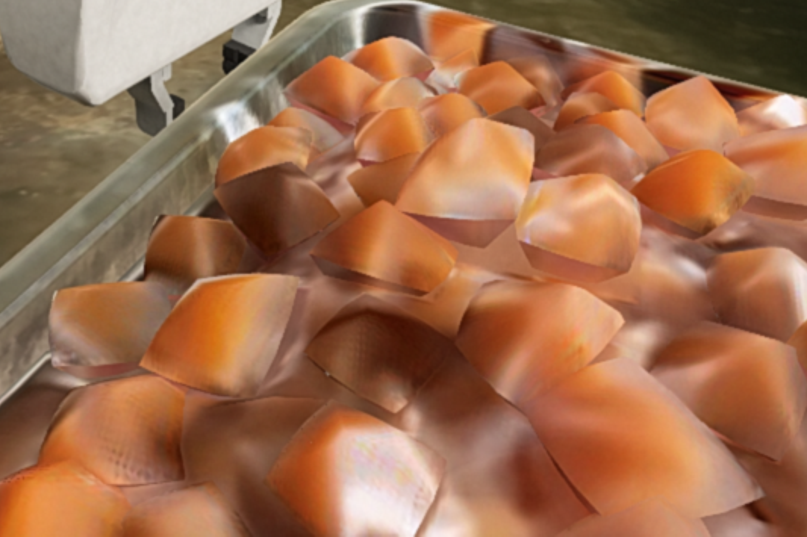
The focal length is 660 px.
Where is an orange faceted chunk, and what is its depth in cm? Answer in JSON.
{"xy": [362, 463], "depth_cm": 8.8}
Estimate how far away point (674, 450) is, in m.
0.086
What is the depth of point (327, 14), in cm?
22.6
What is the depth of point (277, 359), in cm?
12.0
